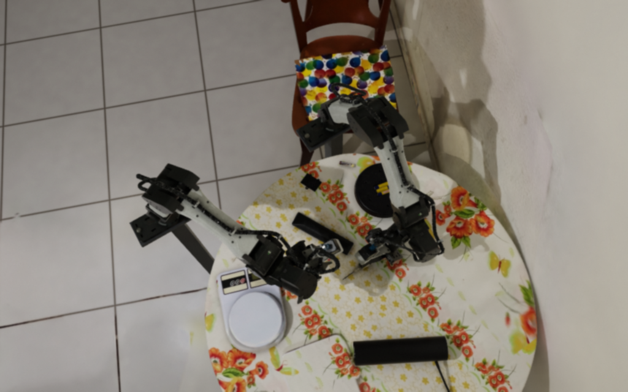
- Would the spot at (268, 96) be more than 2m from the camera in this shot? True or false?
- True.
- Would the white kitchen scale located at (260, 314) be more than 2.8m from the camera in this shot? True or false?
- False.
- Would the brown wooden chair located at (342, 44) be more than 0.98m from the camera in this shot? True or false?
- True.
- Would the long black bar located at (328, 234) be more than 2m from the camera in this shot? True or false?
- False.
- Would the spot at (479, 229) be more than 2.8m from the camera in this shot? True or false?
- False.
